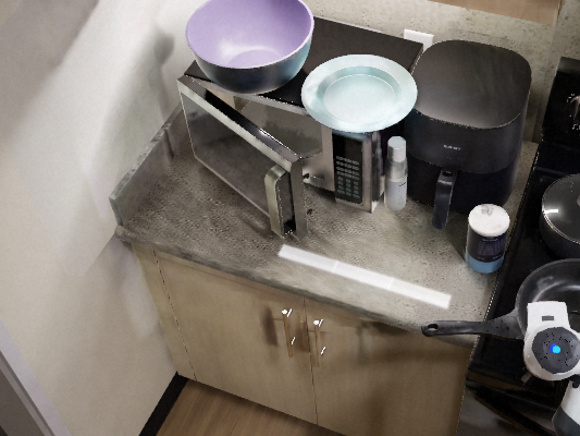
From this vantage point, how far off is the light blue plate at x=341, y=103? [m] The depth is 1.81 m.
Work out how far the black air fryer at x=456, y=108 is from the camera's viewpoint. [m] Roughly 1.77 m.
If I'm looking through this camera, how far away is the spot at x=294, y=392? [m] About 2.36 m from the camera.
